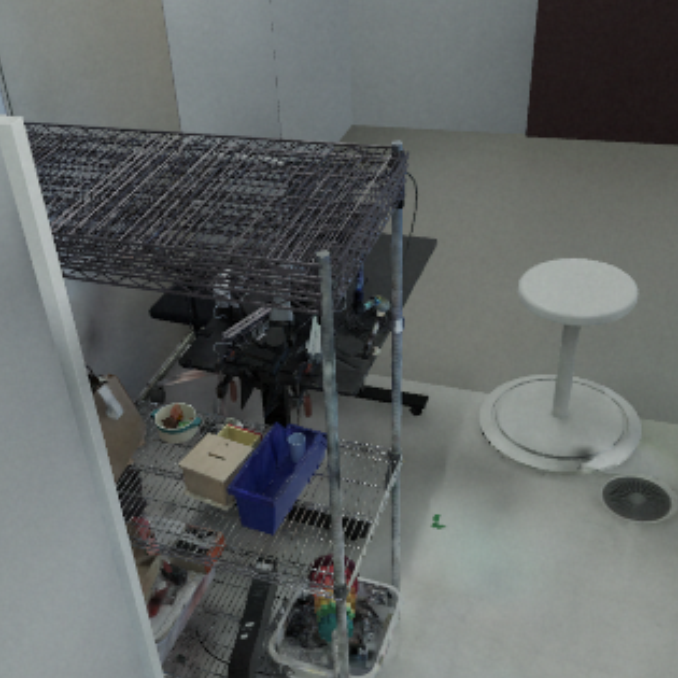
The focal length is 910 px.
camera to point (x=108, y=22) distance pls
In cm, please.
340
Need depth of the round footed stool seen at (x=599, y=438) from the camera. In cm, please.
362
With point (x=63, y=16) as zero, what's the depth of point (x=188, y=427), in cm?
-50
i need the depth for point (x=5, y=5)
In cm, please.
283
